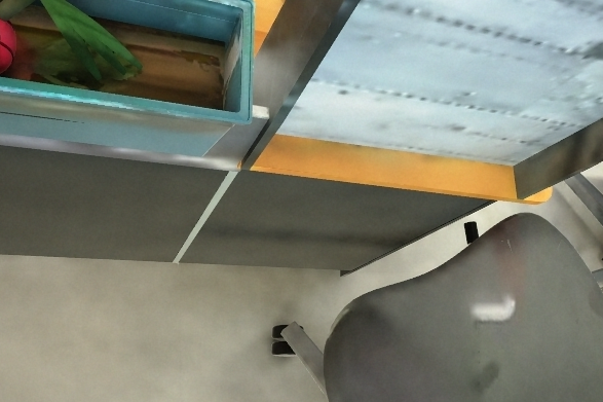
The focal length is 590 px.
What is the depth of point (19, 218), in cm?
75.4
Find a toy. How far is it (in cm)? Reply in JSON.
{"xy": [104, 43], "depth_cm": 39.9}
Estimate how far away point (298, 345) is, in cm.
104.4
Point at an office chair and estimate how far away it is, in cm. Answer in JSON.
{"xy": [498, 343], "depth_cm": 76.9}
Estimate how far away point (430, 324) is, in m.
0.733
